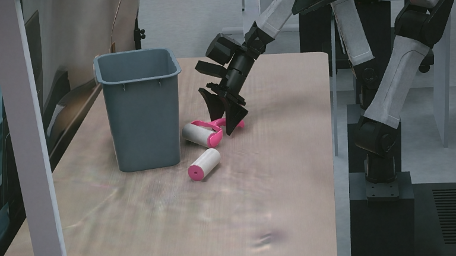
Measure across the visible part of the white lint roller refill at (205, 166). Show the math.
Physical size: about 4.3 cm
Edges: (197, 158), (210, 171)
Size in pixels = sqrt((210 - 197)^2 + (171 - 158)^2) = 18 px
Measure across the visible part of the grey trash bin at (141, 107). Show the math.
Physical size: about 17.1 cm
Edges: (107, 114), (178, 104)
Size in pixels = sqrt((178 - 107)^2 + (114 - 104)^2) = 72 px
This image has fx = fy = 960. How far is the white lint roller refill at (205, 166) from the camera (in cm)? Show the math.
Distance = focal length * physical size / size in pixels = 960 * 4.3 / 18 = 229.3 cm
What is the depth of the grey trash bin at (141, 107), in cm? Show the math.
Distance = focal length * physical size / size in pixels = 960 * 17.1 / 72 = 228.0 cm
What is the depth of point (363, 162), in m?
2.567
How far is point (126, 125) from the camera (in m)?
2.279
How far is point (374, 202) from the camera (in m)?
2.095
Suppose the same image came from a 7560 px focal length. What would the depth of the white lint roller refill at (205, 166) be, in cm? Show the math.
Distance = focal length * physical size / size in pixels = 7560 * 4.3 / 18 = 1806.0 cm
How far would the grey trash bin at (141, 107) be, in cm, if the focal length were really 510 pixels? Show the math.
Distance = focal length * physical size / size in pixels = 510 * 17.1 / 72 = 121.1 cm
